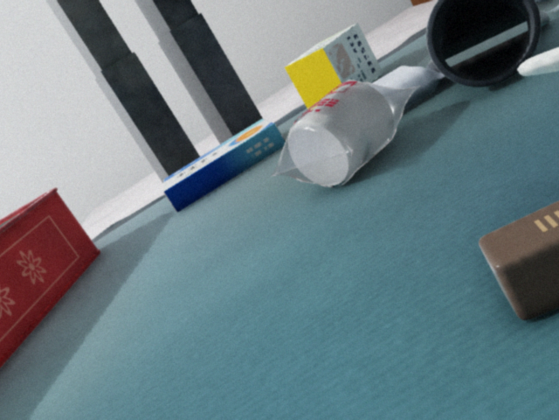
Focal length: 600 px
From this vantage point, how far off is the plastic-wrapped roll at <360, 119>?
270 millimeters.

what is distance of the black hair dryer nozzle at <465, 28> to the camera
322 millimeters.

What depth does the camera see the small brown case at <535, 260> at?
122 millimeters.

In the actual world, the point at <254, 218> is how far from the black hair dryer nozzle at <465, 28>?
151 millimeters.

Tell me which of the point at <376, 352> and the point at <6, 329> is more distant from the lens.
The point at <6, 329>.

